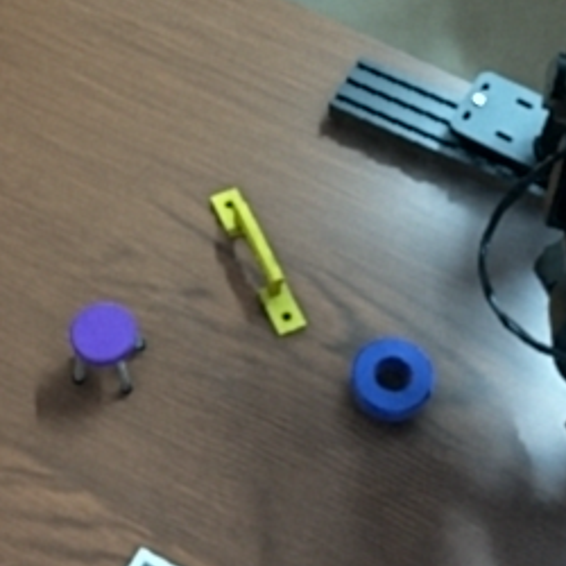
How far into the scene is the stool seen at x=107, y=333, counting from the camera? Answer in metres. Digits only.
=> 0.818
The thick blue ring seen at x=397, y=349 closer than pixel x=460, y=82?
=> yes
Is the grab rail seen at x=236, y=225 in excess of 0.5 meters from the lens?
=> yes
Estimate the distance that separates the thick blue ring seen at x=397, y=349 and the stool seen at x=107, y=333. Answer in metres. Digits only.
=> 0.210
What distance separates pixel x=462, y=177 from the camera? Answer in metres. Digits only.
=> 0.958
Is the gap between the camera and pixel x=118, y=331 smaller than 2 meters?
=> yes
How far off is pixel x=277, y=93 from whoever took this picture? Answer in metres. Digits only.
=> 0.996
How far does the camera sit from pixel x=474, y=358? Answer in metres. Digits only.
=> 0.875
